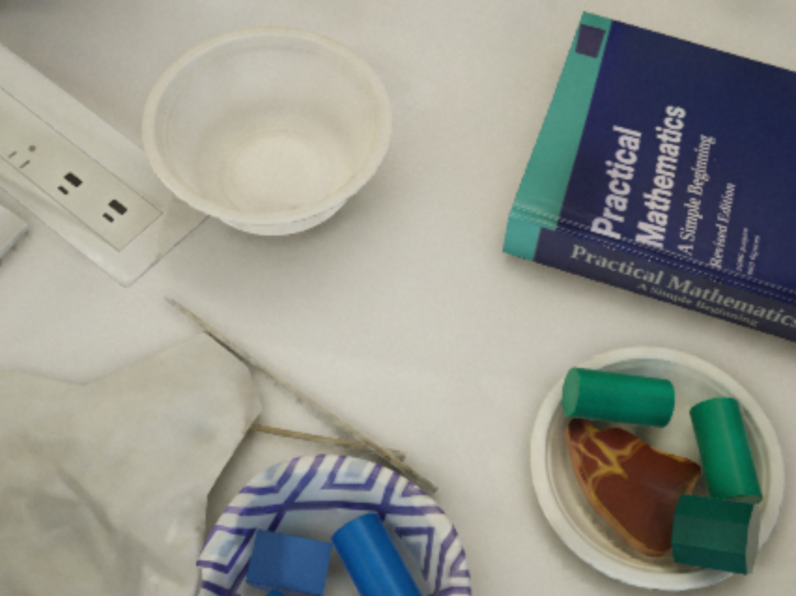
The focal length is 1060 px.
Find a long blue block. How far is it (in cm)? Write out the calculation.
Location: (376, 552)
Edges: (355, 587), (403, 561)
Span in pixels = sqrt((403 - 355)^2 + (587 - 561)^2) = 55 px
Real span: about 2.9 cm
Depth = focal length * real span / span in pixels = 1060 * 2.9 / 55 = 55.9 cm
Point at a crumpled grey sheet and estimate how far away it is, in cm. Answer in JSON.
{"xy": [38, 464], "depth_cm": 60.4}
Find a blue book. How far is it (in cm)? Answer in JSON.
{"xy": [619, 141], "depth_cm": 68.7}
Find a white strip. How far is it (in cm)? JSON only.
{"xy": [107, 167], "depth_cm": 70.9}
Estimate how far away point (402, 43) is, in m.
0.773
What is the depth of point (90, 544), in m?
0.585
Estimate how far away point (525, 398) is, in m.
0.647
